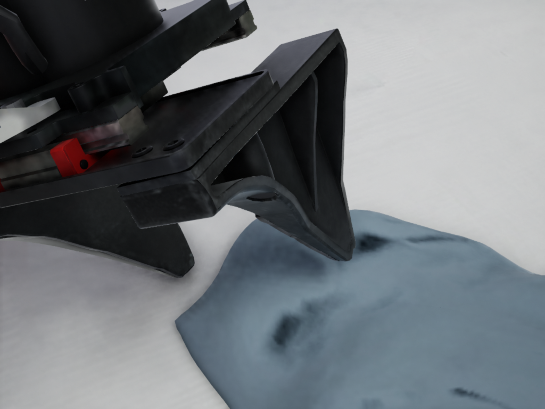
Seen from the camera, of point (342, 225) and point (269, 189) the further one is point (342, 225).
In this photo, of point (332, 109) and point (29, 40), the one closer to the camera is point (29, 40).
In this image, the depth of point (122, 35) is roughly 19.7 cm.
